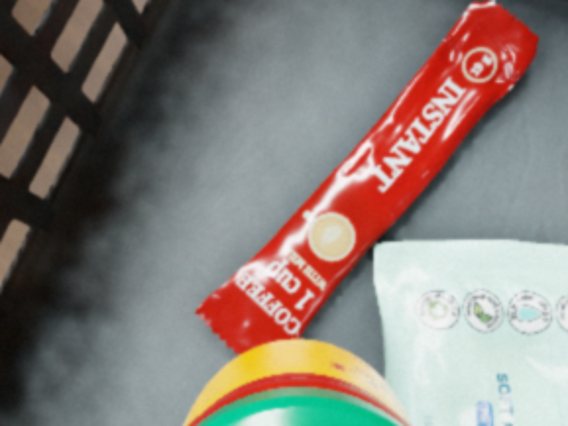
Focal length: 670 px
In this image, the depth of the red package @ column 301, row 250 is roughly 22 centimeters.
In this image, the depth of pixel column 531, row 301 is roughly 21 centimeters.
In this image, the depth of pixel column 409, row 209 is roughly 24 centimeters.
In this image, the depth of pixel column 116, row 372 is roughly 23 centimeters.
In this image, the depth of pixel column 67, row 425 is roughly 23 centimeters.
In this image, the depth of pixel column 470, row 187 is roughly 24 centimeters.
